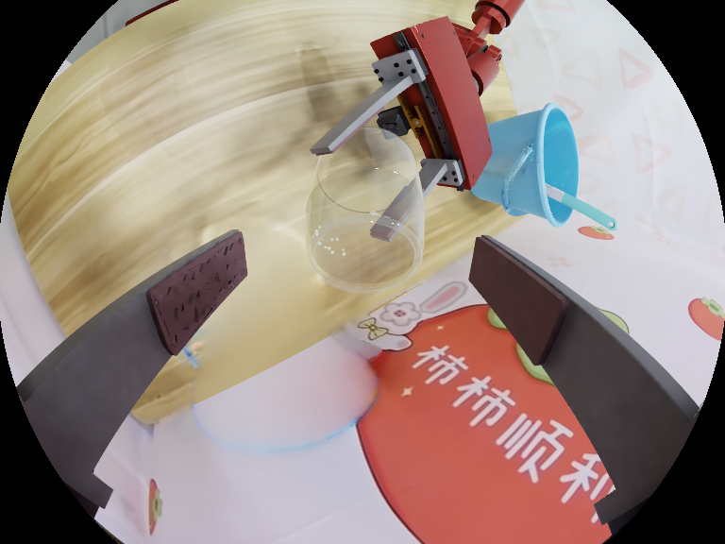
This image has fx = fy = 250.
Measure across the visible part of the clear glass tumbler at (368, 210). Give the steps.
Physical size ≈ 6.2 cm
Edges: (306, 210), (425, 210)
Apparent size = 425 - 306 = 119 px
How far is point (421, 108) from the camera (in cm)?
17.6
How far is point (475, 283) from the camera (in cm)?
9.3
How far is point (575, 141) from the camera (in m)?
0.29
